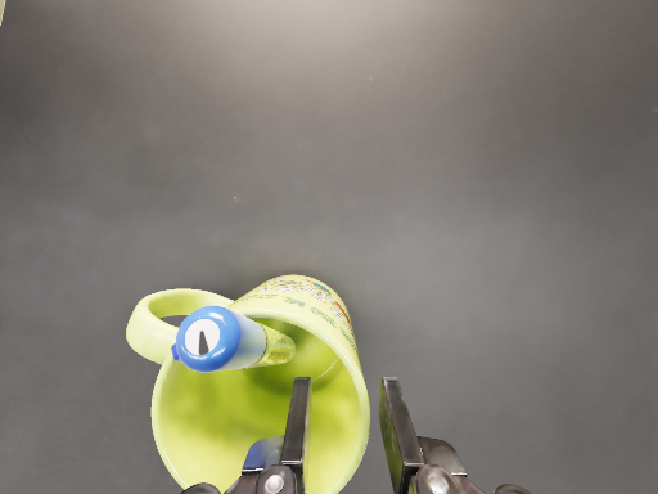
Query: Depth difference? the point at column 34, row 372 vs. the whiteboard marker near column 283, row 347.
1) 0.019 m
2) 0.010 m
3) 0.068 m
4) 0.036 m
Result: 3) 0.068 m
Query: Depth difference? the point at column 280, row 134 vs. the point at column 217, row 445.
1) 0.065 m
2) 0.031 m
3) 0.015 m
Result: 1) 0.065 m
Query: How much distance separates the camera from the point at column 395, row 338?
1) 0.207 m
2) 0.399 m
Result: 1) 0.207 m
Query: Find the depth of the point at column 378, row 323.
1) 0.591 m
2) 0.122 m
3) 0.206 m
4) 0.349 m
Result: 3) 0.206 m
Query: Distance of the point at column 536, row 14 from the lens?
1) 0.193 m
2) 0.046 m
3) 0.397 m
4) 0.094 m
Result: 1) 0.193 m
Query: Say the depth of the point at column 465, row 44.
1) 0.404 m
2) 0.195 m
3) 0.837 m
4) 0.094 m
Result: 2) 0.195 m
Query: Distance from the whiteboard marker near column 283, row 347 to the point at column 280, row 134?
1) 0.296 m
2) 0.141 m
Result: 2) 0.141 m
